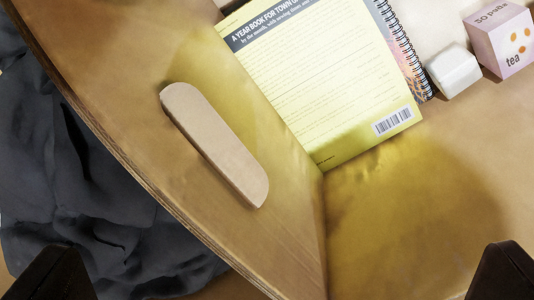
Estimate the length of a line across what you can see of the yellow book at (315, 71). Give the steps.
Physical span ≈ 13.7 cm
Edge pixels: (268, 100), (380, 32)
Span in the image = sqrt((380 - 268)^2 + (100 - 32)^2) = 131 px
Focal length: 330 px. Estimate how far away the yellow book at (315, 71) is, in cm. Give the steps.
Distance from the camera = focal length * physical span / span in the image = 330 * 13.7 / 131 = 34.5 cm
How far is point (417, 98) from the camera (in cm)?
36.5
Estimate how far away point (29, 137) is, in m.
0.286
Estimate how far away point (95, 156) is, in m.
0.231
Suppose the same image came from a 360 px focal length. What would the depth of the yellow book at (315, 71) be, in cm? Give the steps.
Distance from the camera = focal length * physical span / span in the image = 360 * 13.7 / 131 = 37.6 cm
